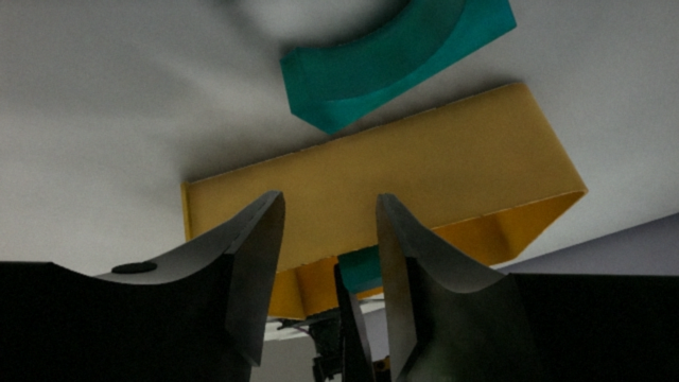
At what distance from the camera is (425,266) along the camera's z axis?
0.277ft

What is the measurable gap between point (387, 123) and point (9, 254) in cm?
24.9

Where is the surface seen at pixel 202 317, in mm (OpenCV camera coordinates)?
(-27, 25, 79)

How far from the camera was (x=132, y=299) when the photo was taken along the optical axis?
0.05 m

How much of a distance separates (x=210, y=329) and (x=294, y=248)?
10.8 centimetres

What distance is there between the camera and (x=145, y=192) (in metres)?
0.22

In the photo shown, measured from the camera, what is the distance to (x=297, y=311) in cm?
34.1

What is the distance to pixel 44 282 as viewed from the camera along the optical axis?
0.127 ft

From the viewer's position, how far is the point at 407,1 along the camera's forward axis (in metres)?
0.14

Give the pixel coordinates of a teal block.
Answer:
[332, 76]

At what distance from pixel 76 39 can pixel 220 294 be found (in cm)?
9.5

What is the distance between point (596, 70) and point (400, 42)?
13.6 cm

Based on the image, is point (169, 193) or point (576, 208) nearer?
point (169, 193)

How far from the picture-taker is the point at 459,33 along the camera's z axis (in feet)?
0.40

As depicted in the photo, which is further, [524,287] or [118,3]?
[118,3]

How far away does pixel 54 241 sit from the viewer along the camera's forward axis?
247 mm

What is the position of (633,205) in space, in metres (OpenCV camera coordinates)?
(0.438, 0.021, 0.585)

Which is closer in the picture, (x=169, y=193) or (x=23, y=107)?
(x=23, y=107)
